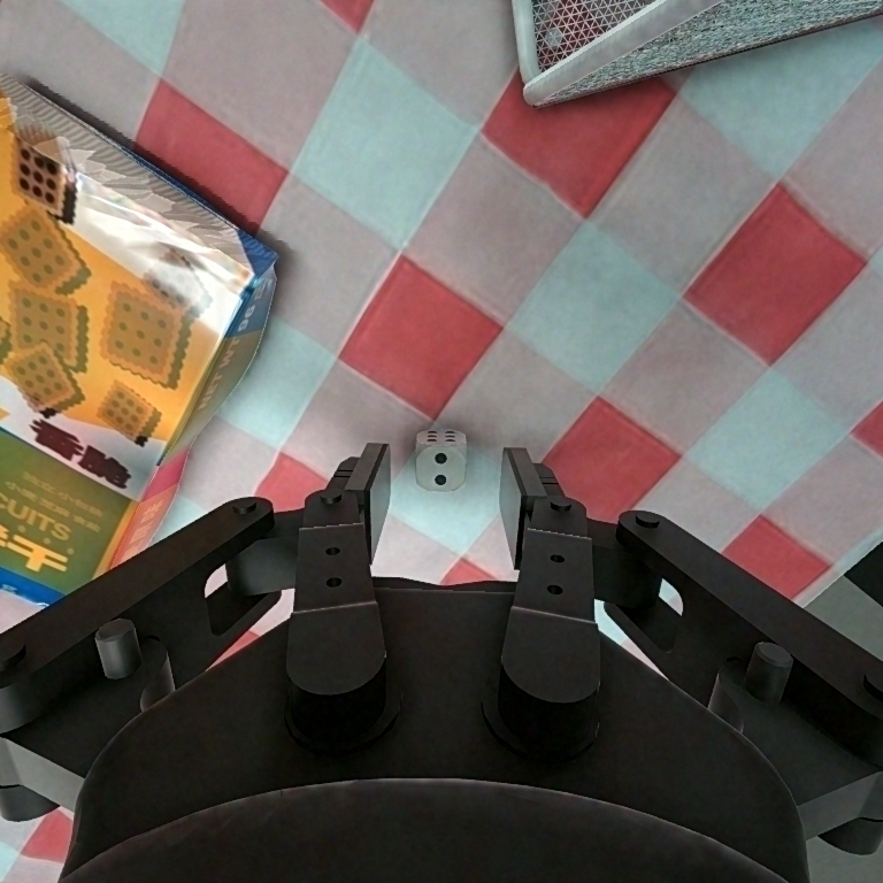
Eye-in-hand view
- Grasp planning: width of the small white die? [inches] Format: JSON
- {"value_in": 0.7}
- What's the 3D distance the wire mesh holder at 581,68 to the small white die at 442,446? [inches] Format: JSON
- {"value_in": 4.2}
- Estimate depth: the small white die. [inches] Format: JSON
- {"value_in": 6.3}
